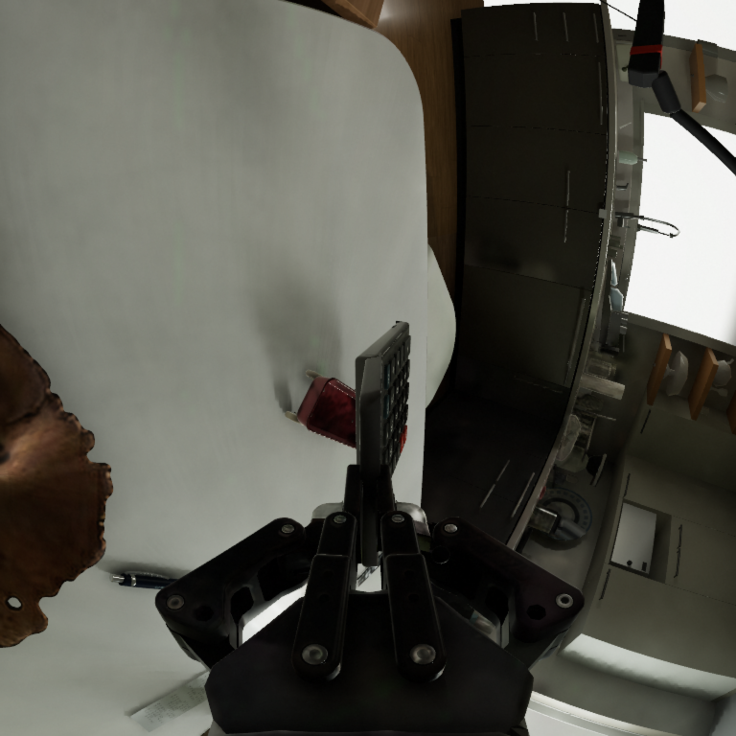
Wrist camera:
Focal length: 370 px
Query: So how much further back is the long white receipt at (183, 699) than the dark blue pen at (126, 579), then, in cm?
Result: Something like 7.7 cm.
Query: I'd like to know the distance between the dark blue pen at (126, 579) and the red toy wagon at (334, 414). Report lengths in cm.
Result: My estimate is 24.2 cm.
Query: If you stretched a string from the long white receipt at (183, 699) straight to the point at (280, 248), how long would it be, in cm?
Result: ~53.7 cm
Query: Quick one: depth of the red toy wagon at (334, 414), in cm?
Result: About 35.0 cm from the camera.
Query: At what distance from the camera does the point at (363, 600) appear, in cm?
Result: Close to 9.2 cm.
